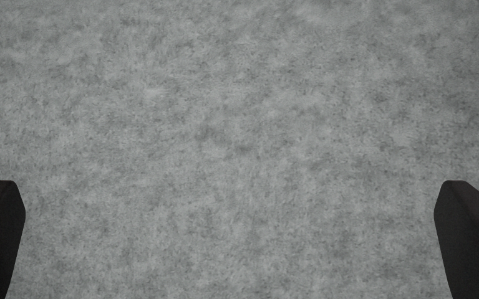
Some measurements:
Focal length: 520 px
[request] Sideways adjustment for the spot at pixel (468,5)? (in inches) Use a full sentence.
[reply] The off-center distance of the spot at pixel (468,5) from the gripper centerline is 6.8 inches to the right.
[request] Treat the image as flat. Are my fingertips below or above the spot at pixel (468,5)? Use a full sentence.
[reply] The fingertips appear below the spot at pixel (468,5) in the image.
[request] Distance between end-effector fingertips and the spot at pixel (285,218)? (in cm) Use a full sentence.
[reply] The gap from the gripper tips to the spot at pixel (285,218) is around 27.3 centimeters.
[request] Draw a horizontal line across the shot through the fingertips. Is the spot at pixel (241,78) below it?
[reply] No.
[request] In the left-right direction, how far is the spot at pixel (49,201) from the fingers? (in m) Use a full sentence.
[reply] Taken left-right from the claw, the spot at pixel (49,201) is located 0.147 meters to the left.
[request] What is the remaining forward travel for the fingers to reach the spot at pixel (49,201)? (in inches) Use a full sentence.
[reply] The spot at pixel (49,201) lies ahead of the gripper tips, along the gripper axis, by 8.6 inches.
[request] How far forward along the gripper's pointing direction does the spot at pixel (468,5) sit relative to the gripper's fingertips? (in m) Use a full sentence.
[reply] Counting only the direction the gripper points, the spot at pixel (468,5) is ahead of the jaw tips by 0.293 meters.
